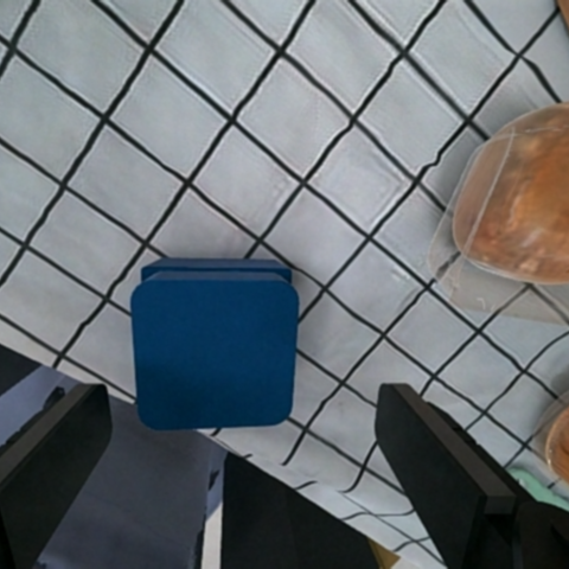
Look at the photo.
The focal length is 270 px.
(1) Homework: in the wrist camera image, how far above or below the gripper axis is the surface at (254, 515)? Report lengths in mm.
Solution: 322 millimetres down
(2) Which way is the blue block @ (218, 319) from the fingertips, left or right, and how far? Report lengths in mm.
Solution: 9 millimetres to the left
(3) Suppose you drive the end effector forward by 50 millimetres. Would you still come up short of the surface at (436, 136)?
Solution: Yes
(4) lateral delta fingertips to the surface at (436, 136)
Report lengths in mm.
Solution: 100 millimetres to the right
(5) What's the camera depth reading for the blue block @ (218, 319)? Report lengths in mm.
Solution: 99 millimetres
